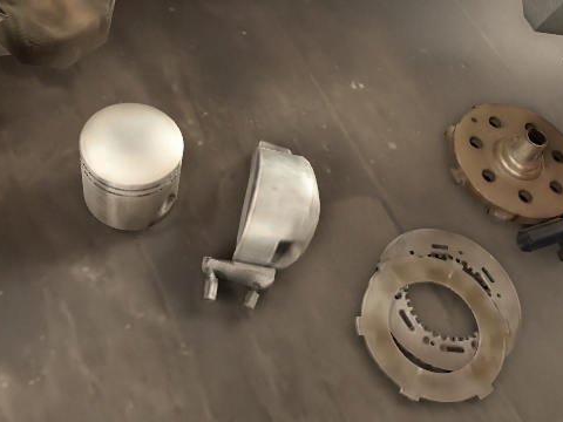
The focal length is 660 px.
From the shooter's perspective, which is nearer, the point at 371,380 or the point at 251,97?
the point at 371,380

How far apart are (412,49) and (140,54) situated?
0.726 ft

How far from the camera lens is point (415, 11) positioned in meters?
0.567

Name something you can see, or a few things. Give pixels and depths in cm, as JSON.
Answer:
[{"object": "friction ring", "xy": [381, 285], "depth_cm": 42.0}, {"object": "silver piston", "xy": [133, 141], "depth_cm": 37.5}, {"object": "bronze clutch hub plate", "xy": [521, 149], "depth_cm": 47.6}, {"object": "silver cover", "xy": [282, 231], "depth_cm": 38.1}]

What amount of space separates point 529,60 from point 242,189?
293mm

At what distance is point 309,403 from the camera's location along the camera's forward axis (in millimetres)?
377

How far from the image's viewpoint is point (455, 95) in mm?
526

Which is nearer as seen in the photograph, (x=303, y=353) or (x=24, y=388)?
(x=24, y=388)

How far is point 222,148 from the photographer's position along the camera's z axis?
0.454 m

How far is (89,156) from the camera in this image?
36.7 centimetres

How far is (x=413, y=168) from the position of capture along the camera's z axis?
48.0cm

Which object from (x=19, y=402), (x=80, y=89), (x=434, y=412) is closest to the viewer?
(x=19, y=402)

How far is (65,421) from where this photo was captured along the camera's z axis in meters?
0.346

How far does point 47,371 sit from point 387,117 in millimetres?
298

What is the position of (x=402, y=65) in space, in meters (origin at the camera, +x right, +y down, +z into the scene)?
(0.098, -0.118, 0.531)

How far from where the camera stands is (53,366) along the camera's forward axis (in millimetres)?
358

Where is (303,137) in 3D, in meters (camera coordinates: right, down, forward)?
(0.016, -0.053, 0.473)

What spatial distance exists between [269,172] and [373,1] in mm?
250
